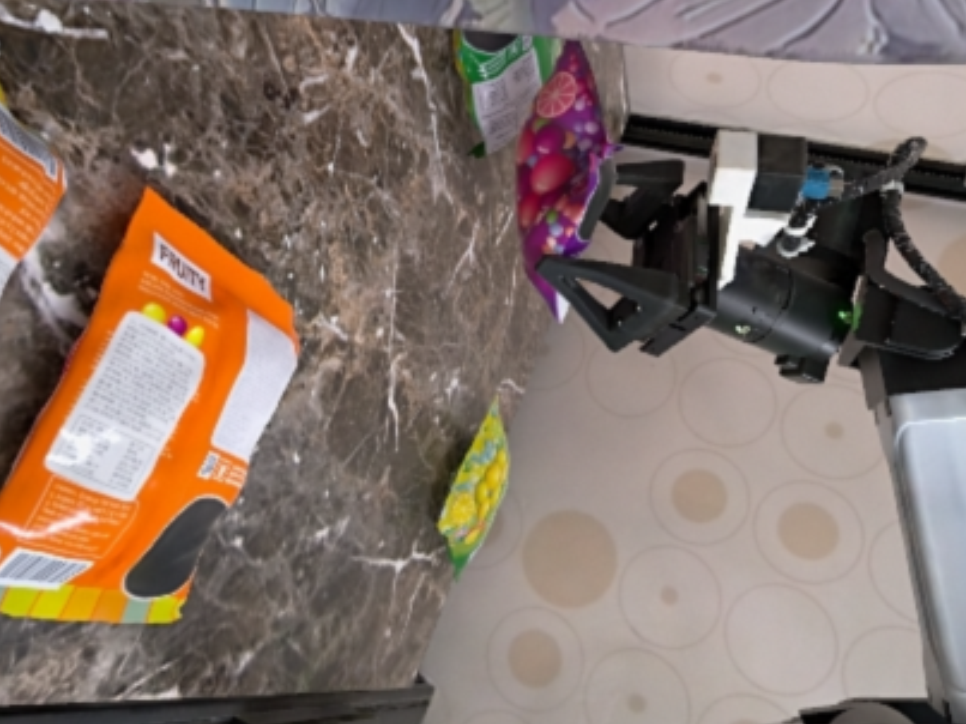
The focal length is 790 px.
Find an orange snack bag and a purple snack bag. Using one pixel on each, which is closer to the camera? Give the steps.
Orange snack bag: at (166, 324), depth: about 30.1 cm
Purple snack bag: at (569, 204), depth: about 45.4 cm
Comparison: 30.1 < 45.4
Closer: orange snack bag
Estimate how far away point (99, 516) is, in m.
0.290
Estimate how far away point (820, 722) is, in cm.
47.9
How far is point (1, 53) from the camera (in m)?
0.251
